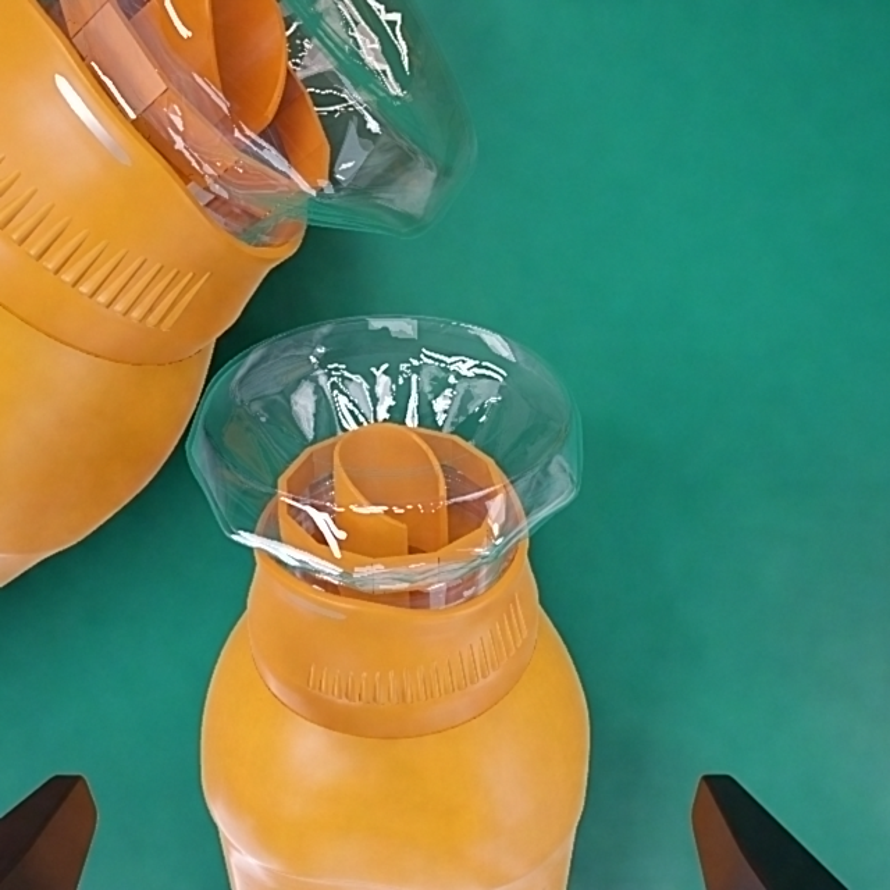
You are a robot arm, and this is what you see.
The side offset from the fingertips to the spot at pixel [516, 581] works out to 0.020 metres right.
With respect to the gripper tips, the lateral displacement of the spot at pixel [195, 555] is 0.056 metres left.
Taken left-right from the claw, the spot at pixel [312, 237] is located 0.018 metres left.
